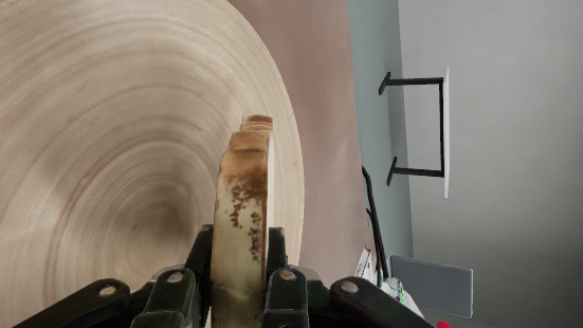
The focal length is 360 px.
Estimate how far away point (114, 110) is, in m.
0.184
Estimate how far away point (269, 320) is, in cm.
8.7
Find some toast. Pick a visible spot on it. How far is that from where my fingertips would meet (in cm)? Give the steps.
Where the fingertips would meet: at (246, 251), depth ~ 15.8 cm
Toast: at (238, 301), depth ~ 11.5 cm
Forward = object depth - fingertip depth = 11.5 - 15.8 = -4.3 cm
Right of the fingertips ~ 0.1 cm
Down from the fingertips ~ 0.0 cm
Total distance = sqrt(forward**2 + right**2 + down**2) = sqrt((-4.3)**2 + 0.1**2 + 0.0**2) = 4.3 cm
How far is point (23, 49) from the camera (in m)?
0.130
